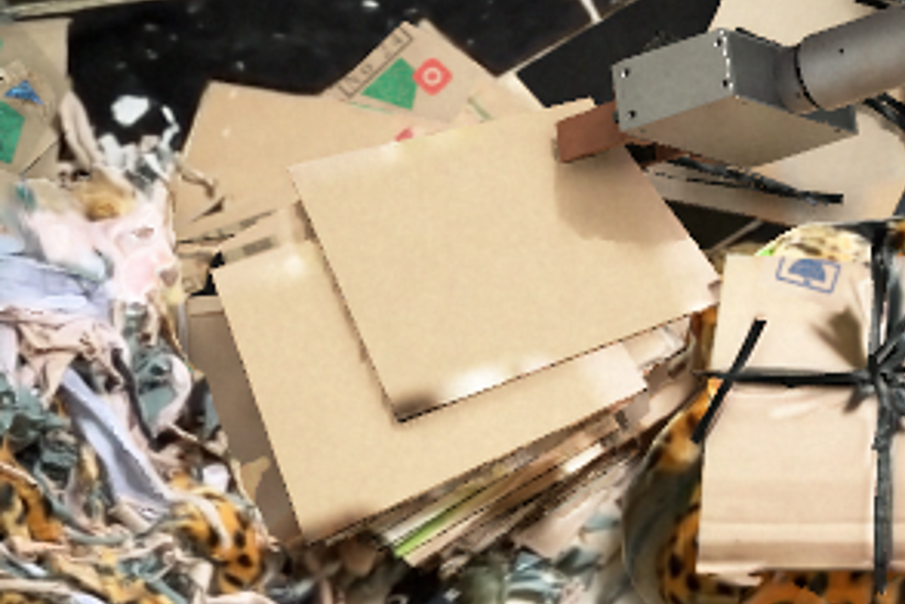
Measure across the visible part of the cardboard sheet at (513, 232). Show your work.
True size: about 20.9 cm
Edges: (342, 296), (651, 181)
Size in the image = sqrt((651 - 342)^2 + (296 - 181)^2) = 330 px
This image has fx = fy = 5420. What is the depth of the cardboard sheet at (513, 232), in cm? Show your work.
Distance from the camera = focal length * true size / size in the image = 5420 * 20.9 / 330 = 343.3 cm
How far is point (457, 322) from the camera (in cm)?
329.7
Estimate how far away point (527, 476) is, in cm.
326.2
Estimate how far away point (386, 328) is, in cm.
328.9
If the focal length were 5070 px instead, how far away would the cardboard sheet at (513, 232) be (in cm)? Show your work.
Distance from the camera = focal length * true size / size in the image = 5070 * 20.9 / 330 = 321.1 cm
